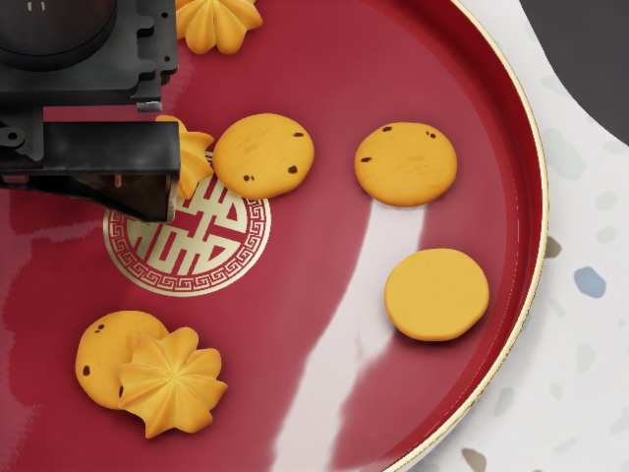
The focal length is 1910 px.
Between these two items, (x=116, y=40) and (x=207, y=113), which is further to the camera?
(x=207, y=113)

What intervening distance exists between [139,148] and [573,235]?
199 mm

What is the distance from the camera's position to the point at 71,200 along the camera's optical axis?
814mm

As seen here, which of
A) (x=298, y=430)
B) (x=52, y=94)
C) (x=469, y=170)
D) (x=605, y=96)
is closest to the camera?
(x=605, y=96)

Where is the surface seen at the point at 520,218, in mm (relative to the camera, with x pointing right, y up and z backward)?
(87, 7, -801)

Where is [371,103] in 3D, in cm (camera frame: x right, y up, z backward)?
(2.5, 5.8, -83.2)

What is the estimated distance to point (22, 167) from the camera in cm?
70.2

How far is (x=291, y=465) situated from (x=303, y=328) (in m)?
0.060

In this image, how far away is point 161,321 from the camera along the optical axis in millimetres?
785

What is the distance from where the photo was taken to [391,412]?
761 mm

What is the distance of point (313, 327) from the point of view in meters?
0.780

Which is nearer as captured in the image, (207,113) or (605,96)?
(605,96)

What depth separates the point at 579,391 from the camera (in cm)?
76.8

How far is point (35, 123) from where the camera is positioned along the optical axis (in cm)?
70.7

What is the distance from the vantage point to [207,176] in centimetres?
81.6

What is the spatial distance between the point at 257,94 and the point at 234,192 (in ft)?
0.170

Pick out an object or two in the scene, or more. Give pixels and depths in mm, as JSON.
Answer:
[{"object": "orange round cookie", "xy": [408, 157], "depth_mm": 807}, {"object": "golden round cookie", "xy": [425, 289], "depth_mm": 776}]

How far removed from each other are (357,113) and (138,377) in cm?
16.0
